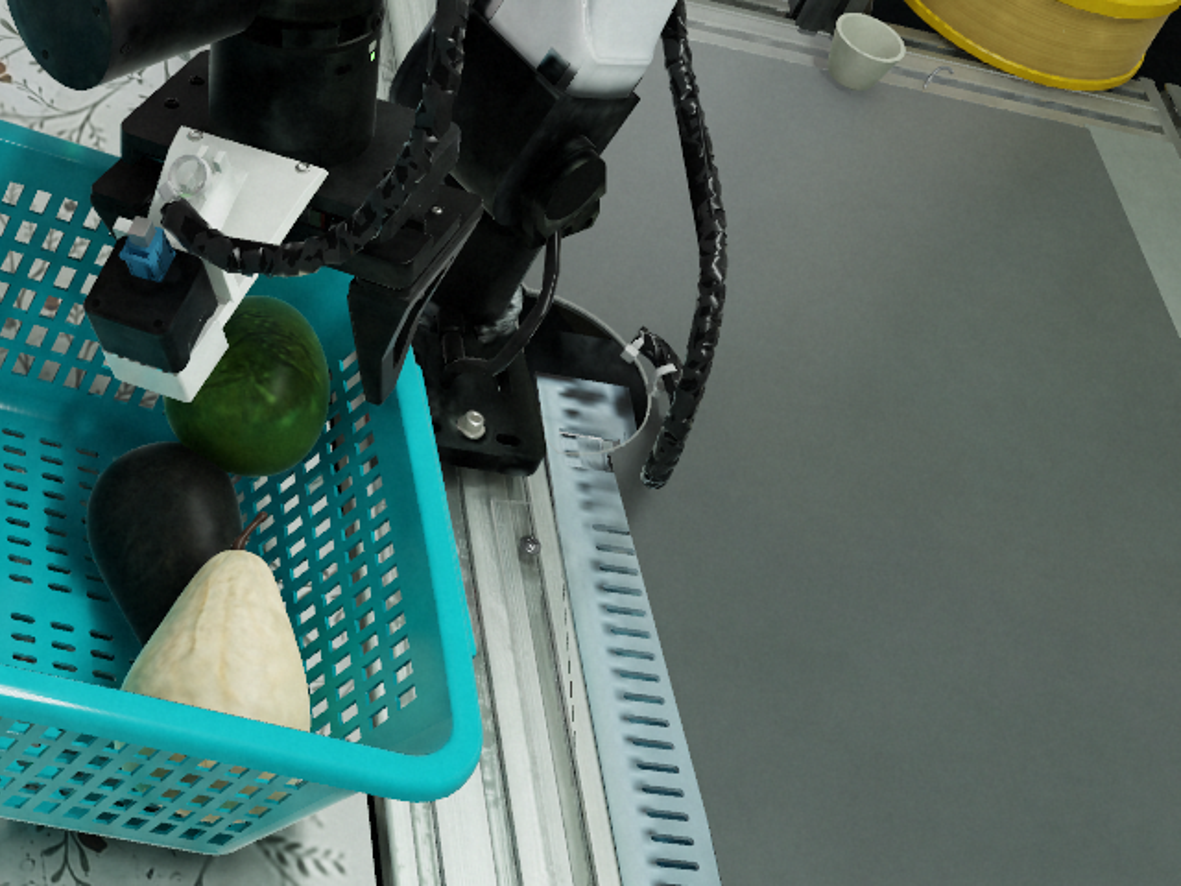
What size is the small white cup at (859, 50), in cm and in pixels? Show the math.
Physical size ≈ 3.7 cm
Edges: (836, 27), (884, 75)
Size in pixels = √((884 − 836)² + (75 − 27)²) = 68 px
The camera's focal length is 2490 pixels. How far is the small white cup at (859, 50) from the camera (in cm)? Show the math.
Distance from the camera = focal length × physical size ÷ size in pixels = 2490 × 3.7 ÷ 68 = 135.5 cm
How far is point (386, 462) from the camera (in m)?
0.896
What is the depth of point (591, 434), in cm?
108.5
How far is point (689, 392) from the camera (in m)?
0.939
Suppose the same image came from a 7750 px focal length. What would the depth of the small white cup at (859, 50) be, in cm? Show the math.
Distance from the camera = focal length × physical size ÷ size in pixels = 7750 × 3.7 ÷ 68 = 421.7 cm
